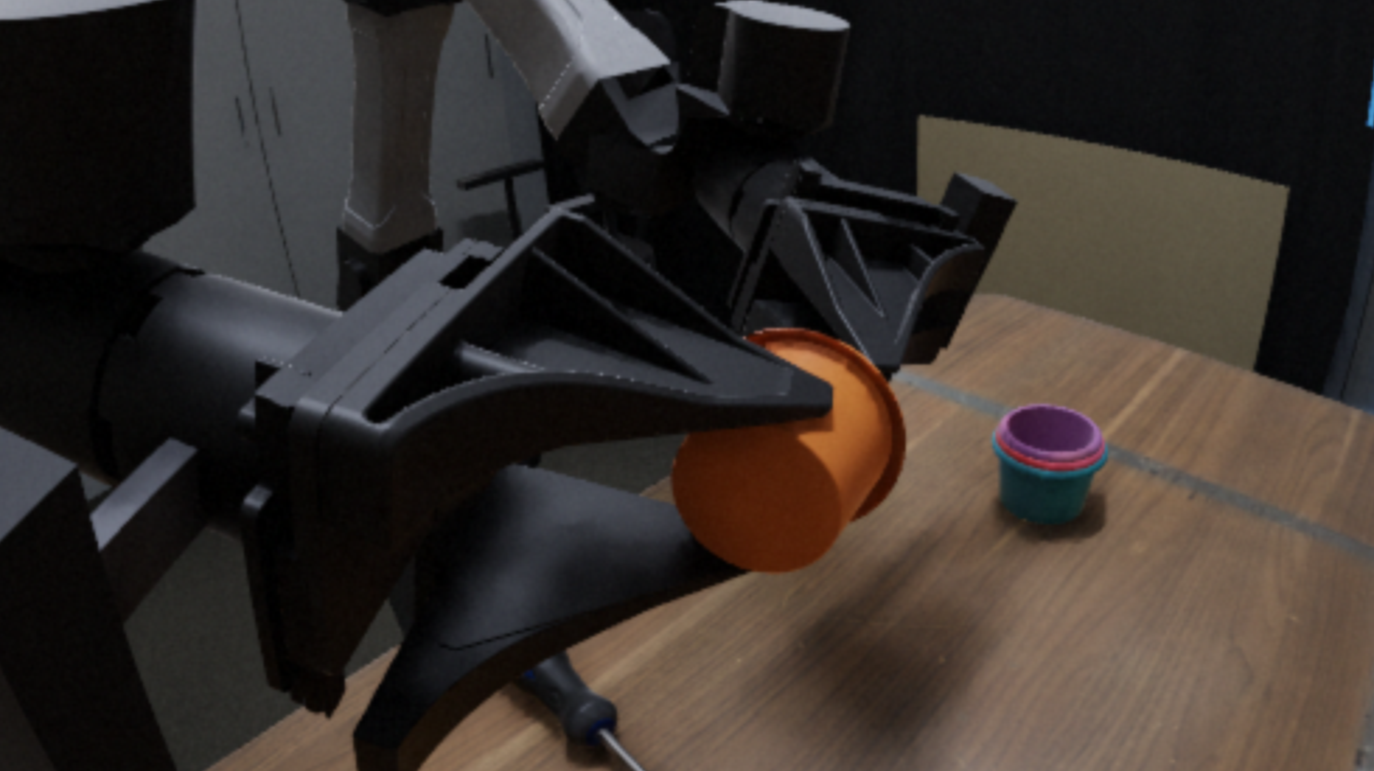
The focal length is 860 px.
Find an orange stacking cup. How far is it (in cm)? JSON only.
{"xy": [758, 480], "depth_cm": 20.4}
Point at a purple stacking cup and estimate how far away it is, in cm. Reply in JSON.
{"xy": [1019, 427], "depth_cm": 53.8}
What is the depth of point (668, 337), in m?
0.196
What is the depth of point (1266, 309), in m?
1.655
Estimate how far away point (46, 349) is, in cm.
13.7
